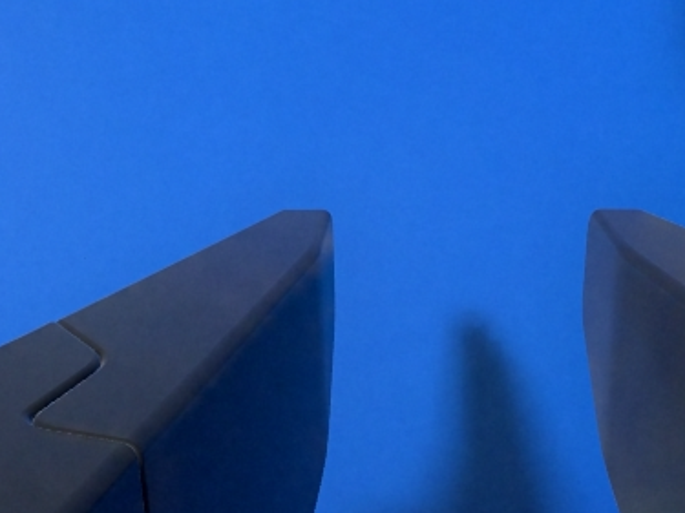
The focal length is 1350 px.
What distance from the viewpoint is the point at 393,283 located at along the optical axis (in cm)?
17.6

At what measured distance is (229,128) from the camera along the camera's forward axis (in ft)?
0.540

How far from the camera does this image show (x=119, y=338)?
0.070m

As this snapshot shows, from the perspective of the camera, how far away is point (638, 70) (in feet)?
0.520

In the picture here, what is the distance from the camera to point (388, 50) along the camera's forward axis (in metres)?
0.158

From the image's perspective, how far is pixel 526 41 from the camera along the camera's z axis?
157 millimetres

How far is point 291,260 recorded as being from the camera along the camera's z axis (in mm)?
87

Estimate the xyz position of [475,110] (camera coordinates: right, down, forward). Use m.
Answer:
(0.016, -0.018, 0.162)

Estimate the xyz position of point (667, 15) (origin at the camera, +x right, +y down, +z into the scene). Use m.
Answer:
(0.038, -0.028, 0.155)

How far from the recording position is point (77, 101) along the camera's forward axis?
0.163 meters

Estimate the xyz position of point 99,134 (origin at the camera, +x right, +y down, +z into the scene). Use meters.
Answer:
(-0.030, -0.015, 0.166)

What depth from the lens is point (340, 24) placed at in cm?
15.7
